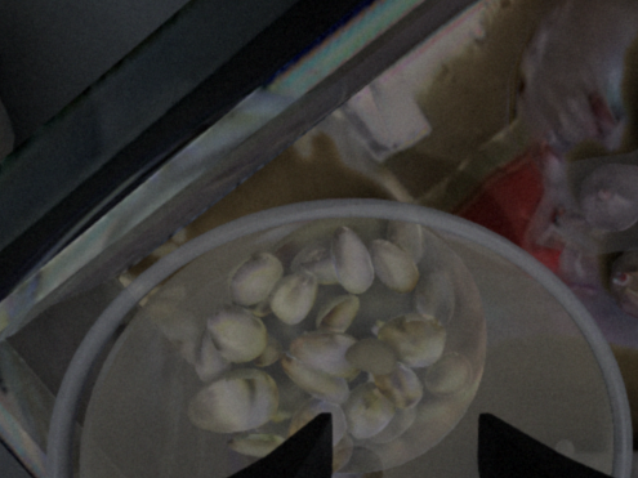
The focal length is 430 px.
How far forward along the gripper's axis does point [206, 152] sit relative to the gripper's fingertips? About 4.9 cm, forward only.
How far left or right of the fingertips is point [206, 152]? 6.4 cm left or so.
What move in the gripper's own frame would carry the fingertips to point [558, 124]? The move is 9.4 cm right, 8.2 cm up and 15.0 cm forward.
Teleop check: in the wrist view, should I jog up or down to line up with point [206, 152], and how far? Roughly 6.9 cm up.
